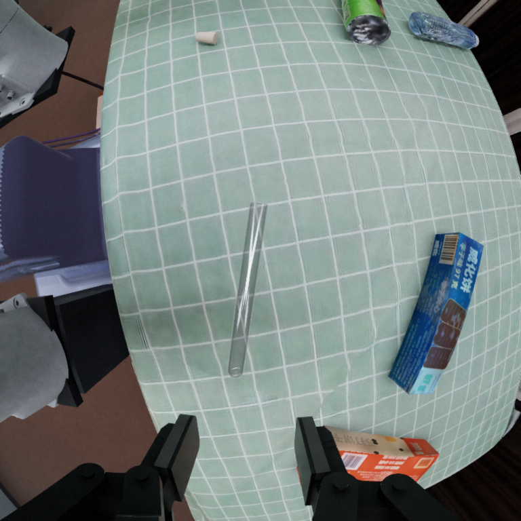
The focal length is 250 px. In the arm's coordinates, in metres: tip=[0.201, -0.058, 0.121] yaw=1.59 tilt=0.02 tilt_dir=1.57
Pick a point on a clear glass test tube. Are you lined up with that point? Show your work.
Clear glass test tube: at (250, 280)
Going straight down, the gripper lands at: (251, 323)
Offset right in the image ≈ 0.000 m
Offset up in the image ≈ 0.052 m
Image right, in the arm's axes = (cos(yaw), sin(yaw)) = (cos(1.59), sin(1.59)) = (-0.019, 1.000)
Image up, in the arm's axes = (-sin(yaw), cos(yaw)) = (-1.000, -0.019)
Move = offset right × image right + offset up × image up = 0.000 × (-0.019, 1.000) + 0.052 × (-1.000, -0.019) = (-0.052, -0.001) m
New position = tip + move = (0.201, -0.058) + (-0.052, -0.001) = (0.149, -0.059) m
Length of the move = √((-0.052)² + (-0.001)²) = 0.052 m
Lined up (within 0.02 m)? 0.052 ≥ 0.02, so no
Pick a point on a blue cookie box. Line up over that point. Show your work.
Blue cookie box: at (439, 286)
Going straight down, the gripper lands at: (251, 323)
Offset right in the image ≈ 0.223 m
Offset up in the image ≈ 0.043 m
Image right, in the arm's axes = (cos(yaw), sin(yaw)) = (cos(1.59), sin(1.59)) = (-0.019, 1.000)
Image up, in the arm's axes = (-sin(yaw), cos(yaw)) = (-1.000, -0.019)
Move = offset right × image right + offset up × image up = 0.223 × (-0.019, 1.000) + 0.043 × (-1.000, -0.019) = (-0.047, 0.222) m
New position = tip + move = (0.201, -0.058) + (-0.047, 0.222) = (0.154, 0.164) m
Length of the move = √((-0.047)² + 0.222²) = 0.227 m
Lined up to begin with (within 0.02 m)? 0.227 ≥ 0.02, so no
